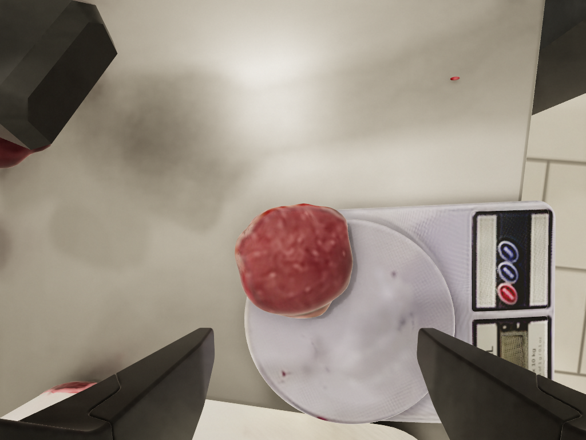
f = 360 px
Taking depth into account, the spot at (227, 190) and the spot at (496, 411) are 24cm apart.
The spot at (496, 411) lies at roughly 7cm from the camera.
The depth of the spot at (403, 145) is 27cm.
From the camera's viewpoint, the farther of the spot at (502, 57) and the spot at (582, 4) is the spot at (582, 4).
